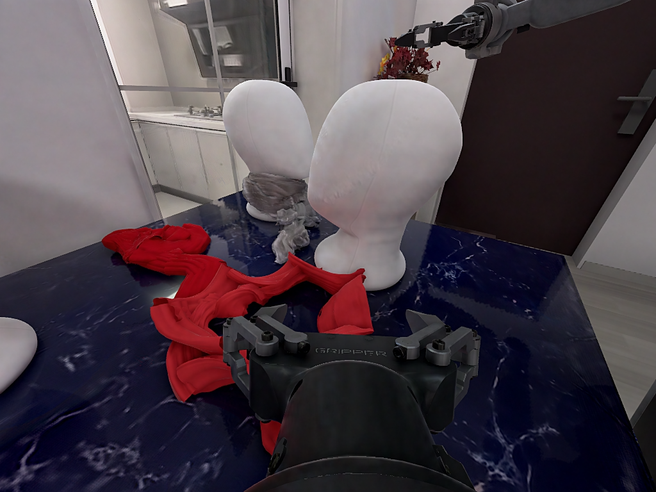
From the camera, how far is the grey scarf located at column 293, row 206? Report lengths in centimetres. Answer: 58.5 centimetres
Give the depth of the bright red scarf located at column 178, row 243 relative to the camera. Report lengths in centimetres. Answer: 46.2 centimetres
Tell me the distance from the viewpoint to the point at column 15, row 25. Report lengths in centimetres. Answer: 37.0 centimetres
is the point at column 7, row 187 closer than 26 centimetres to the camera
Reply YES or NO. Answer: NO
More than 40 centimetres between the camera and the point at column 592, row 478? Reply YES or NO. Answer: NO
